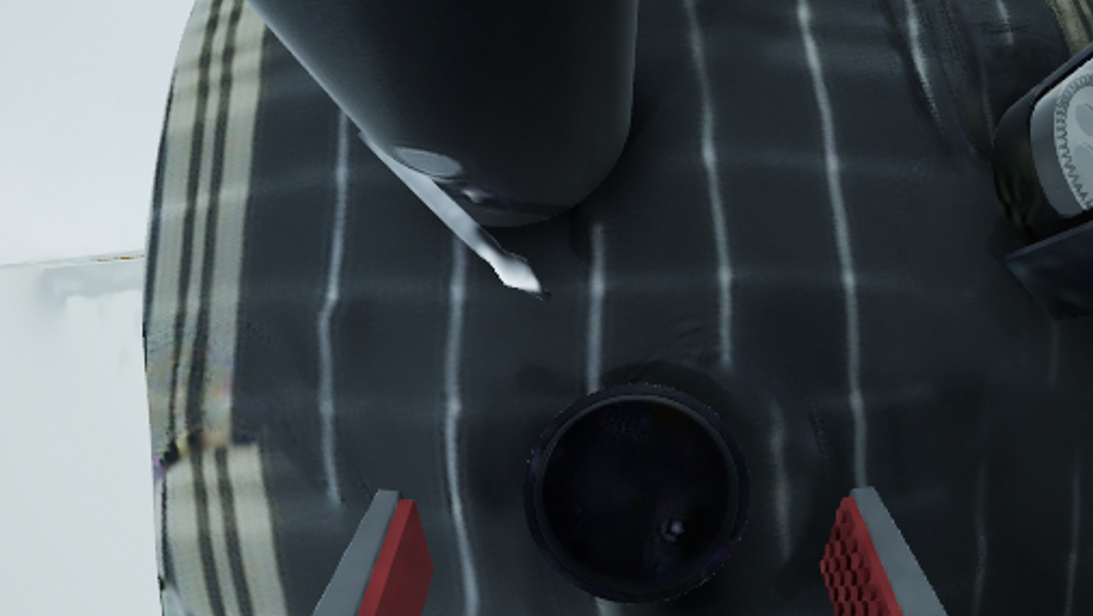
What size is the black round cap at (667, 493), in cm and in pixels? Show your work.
Real size ≈ 6.0 cm
Opposite edges: (523, 493), (749, 493)
Apparent size = 749 - 523 = 226 px
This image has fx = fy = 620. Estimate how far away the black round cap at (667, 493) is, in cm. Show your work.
Distance from the camera = focal length × real size / apparent size = 620 × 6.0 / 226 = 16.5 cm
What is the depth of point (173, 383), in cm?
17.7
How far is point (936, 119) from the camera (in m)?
0.196
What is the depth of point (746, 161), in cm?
19.2
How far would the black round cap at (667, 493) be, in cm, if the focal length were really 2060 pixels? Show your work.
Distance from the camera = focal length × real size / apparent size = 2060 × 6.0 / 226 = 54.7 cm
